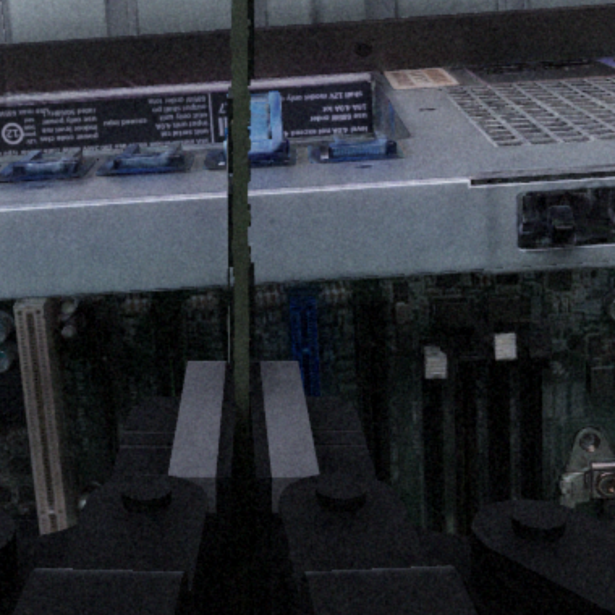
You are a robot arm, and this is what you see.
Distance of the ram stick seen at (238, 316) from the lens? Roughly is fine.
~14 cm
Let me know the depth of point (83, 329). Roughly is fine.
~37 cm
Depth to point (52, 546), please. Roughly is fine.
~12 cm
How far is point (334, 492) away from the ram stick seen at (238, 316)? Roughly is fine.
~3 cm
Check whether the distance from the camera to point (356, 199) is below 40 cm.
Yes
What's the range from the camera to point (581, 26)? Roughly is fine.
~34 cm
